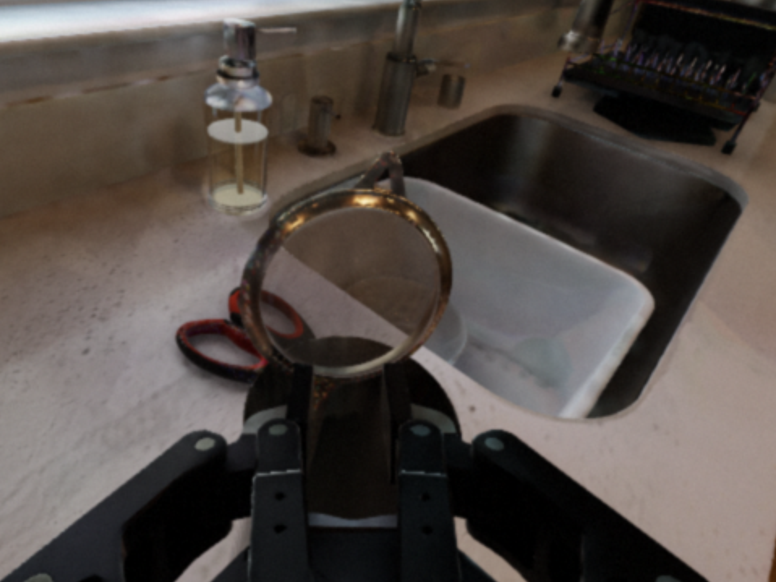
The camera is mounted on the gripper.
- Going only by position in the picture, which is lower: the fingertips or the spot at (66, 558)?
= the spot at (66, 558)
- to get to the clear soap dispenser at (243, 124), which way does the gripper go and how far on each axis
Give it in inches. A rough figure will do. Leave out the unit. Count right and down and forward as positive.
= -4, -3, 14
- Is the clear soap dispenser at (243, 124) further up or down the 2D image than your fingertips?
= up
